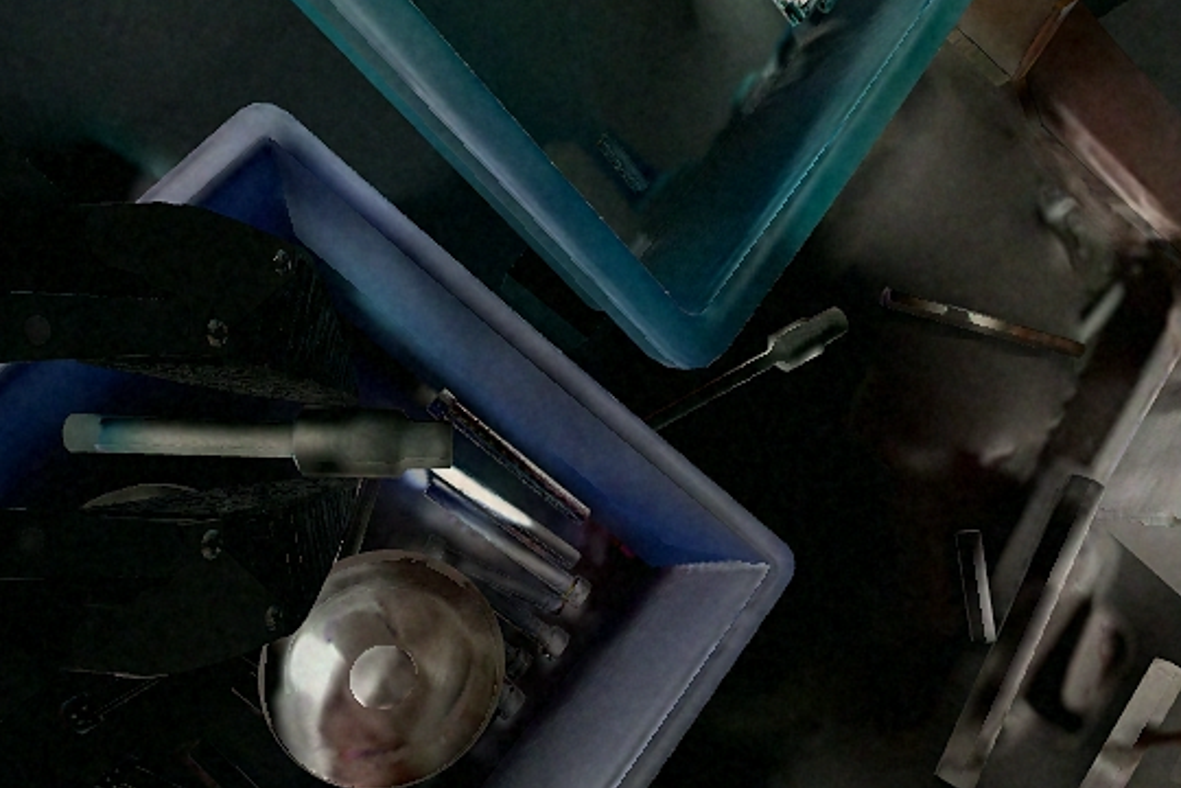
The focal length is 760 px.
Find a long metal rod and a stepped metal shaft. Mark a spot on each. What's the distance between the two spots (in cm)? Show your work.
Long metal rod: at (1020, 627), depth: about 32.5 cm
Stepped metal shaft: at (361, 452), depth: about 18.5 cm
Gap across the image: about 24.3 cm
Depth gap = 32.5 - 18.5 = 14.0 cm
Straight-line distance = sqrt(gap across the image^2 + depth gap^2) = sqrt(24.3^2 + 14.0^2) = 28.0 cm
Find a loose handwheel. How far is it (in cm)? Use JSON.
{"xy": [342, 679], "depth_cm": 23.6}
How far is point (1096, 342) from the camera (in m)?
0.36
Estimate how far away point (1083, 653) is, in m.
0.35
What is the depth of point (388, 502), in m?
0.26
